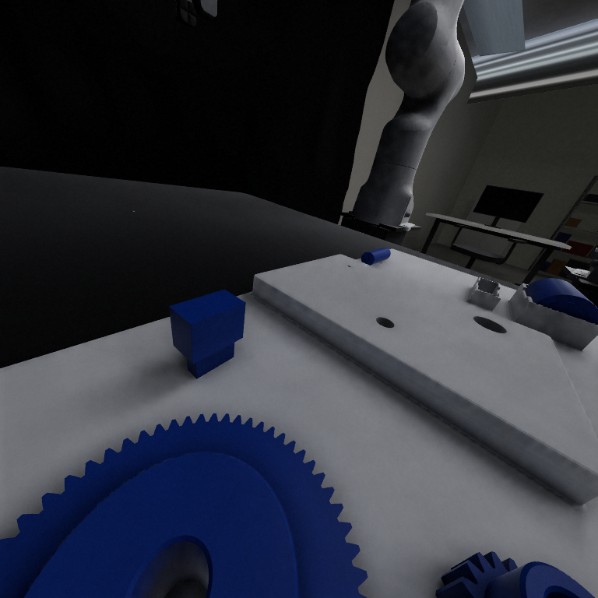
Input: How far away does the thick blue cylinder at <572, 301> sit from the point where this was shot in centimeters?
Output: 15.3 cm
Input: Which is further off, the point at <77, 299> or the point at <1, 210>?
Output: The point at <1, 210>
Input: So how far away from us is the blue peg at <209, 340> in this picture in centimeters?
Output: 7.4 cm
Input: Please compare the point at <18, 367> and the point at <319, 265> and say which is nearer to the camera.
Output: The point at <18, 367>
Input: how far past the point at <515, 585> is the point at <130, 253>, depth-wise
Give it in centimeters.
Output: 13.9 cm
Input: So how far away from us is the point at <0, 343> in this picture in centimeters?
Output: 8.5 cm
